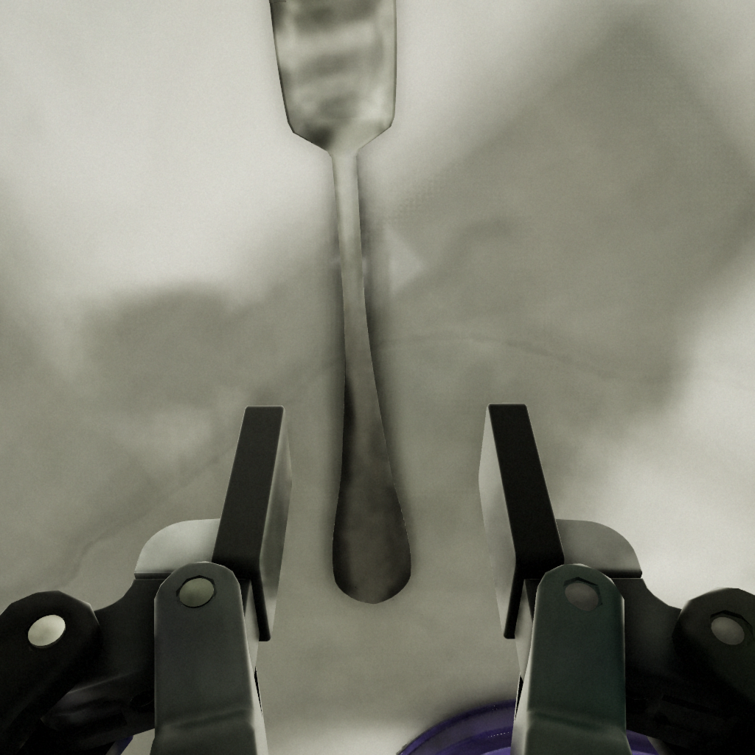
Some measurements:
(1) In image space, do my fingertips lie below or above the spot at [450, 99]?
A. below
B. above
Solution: A
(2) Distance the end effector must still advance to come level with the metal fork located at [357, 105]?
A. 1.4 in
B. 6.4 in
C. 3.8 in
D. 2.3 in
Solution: D
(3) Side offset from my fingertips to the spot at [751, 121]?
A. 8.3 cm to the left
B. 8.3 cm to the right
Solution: B
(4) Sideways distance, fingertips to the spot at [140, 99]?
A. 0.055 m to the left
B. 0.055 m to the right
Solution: A
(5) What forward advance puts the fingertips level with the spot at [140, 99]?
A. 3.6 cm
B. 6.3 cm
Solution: B
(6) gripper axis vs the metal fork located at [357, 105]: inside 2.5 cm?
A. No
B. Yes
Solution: A
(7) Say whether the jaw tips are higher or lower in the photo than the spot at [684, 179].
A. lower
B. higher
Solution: A
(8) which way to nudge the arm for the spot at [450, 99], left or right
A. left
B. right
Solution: B
